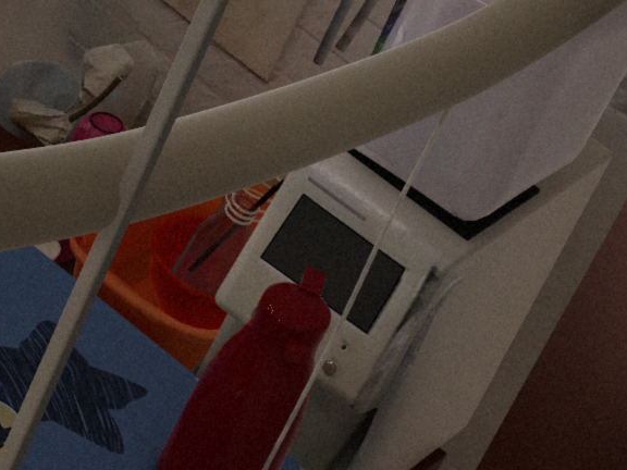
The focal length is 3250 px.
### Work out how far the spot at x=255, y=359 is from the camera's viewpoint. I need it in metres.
3.47 meters

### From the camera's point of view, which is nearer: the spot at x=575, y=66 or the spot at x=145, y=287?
the spot at x=575, y=66

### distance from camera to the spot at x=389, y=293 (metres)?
3.68 meters

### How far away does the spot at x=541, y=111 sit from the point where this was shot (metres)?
3.61 meters

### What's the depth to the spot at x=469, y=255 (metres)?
3.69 meters

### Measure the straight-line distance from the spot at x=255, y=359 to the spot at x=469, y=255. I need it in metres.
0.34 meters

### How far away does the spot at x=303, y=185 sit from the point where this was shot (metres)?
3.71 meters

